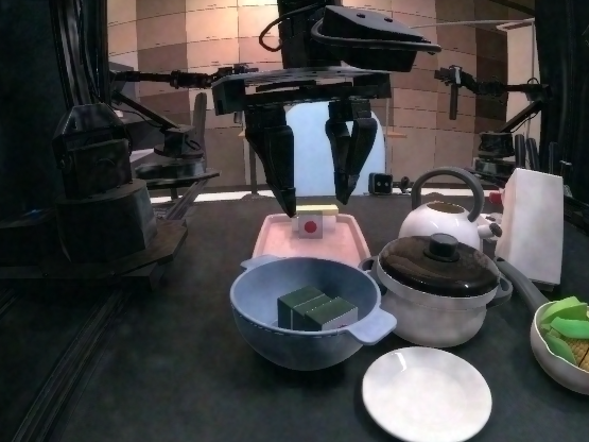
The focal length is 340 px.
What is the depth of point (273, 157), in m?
0.24
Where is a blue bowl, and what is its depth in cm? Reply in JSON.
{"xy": [323, 274], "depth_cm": 32.1}
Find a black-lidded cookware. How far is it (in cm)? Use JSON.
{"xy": [467, 276], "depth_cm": 23.9}
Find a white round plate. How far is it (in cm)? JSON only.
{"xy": [426, 395], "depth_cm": 21.7}
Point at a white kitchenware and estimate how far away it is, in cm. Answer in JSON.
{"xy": [436, 218], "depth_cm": 38.3}
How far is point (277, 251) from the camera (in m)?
0.46
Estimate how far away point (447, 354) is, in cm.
24.5
